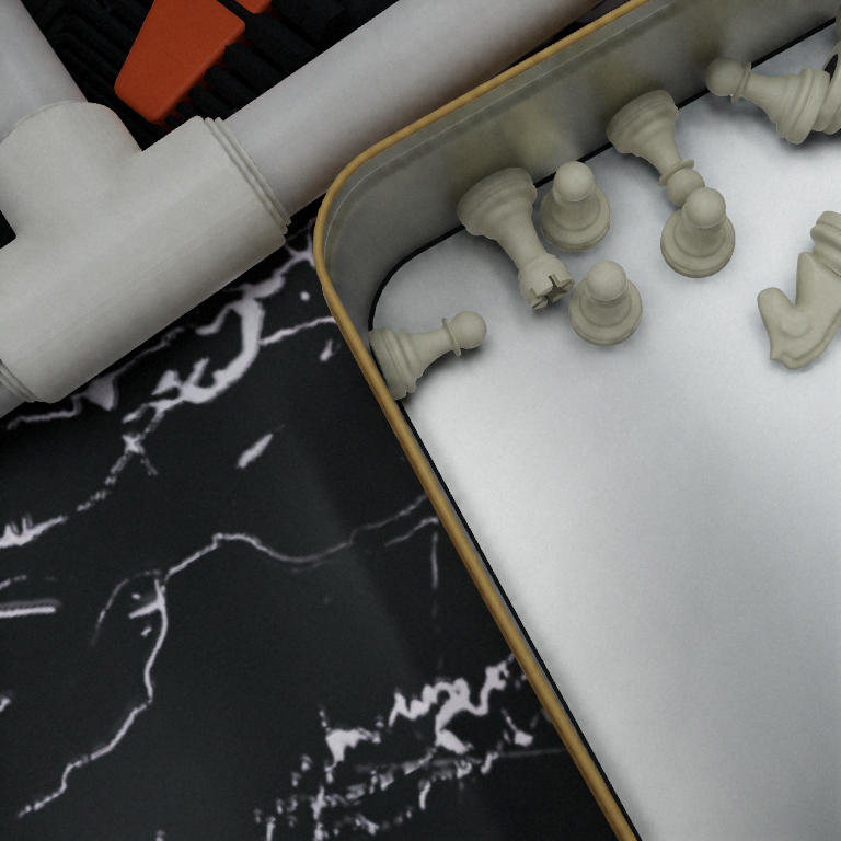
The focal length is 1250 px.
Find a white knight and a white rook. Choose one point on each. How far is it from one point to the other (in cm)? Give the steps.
White knight: pixel (808, 319), depth ≈ 26.0 cm
White rook: pixel (515, 231), depth ≈ 26.9 cm
Difference across the image ≈ 6.3 cm
Depth difference = 26.9 - 26.0 = 0.9 cm
Straight-line distance = sqrt(difference across the image^2 + depth difference^2) = sqrt(6.3^2 + 0.9^2) = 6.4 cm
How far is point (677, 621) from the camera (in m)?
0.258
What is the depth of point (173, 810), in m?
0.268
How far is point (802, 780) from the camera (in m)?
0.248
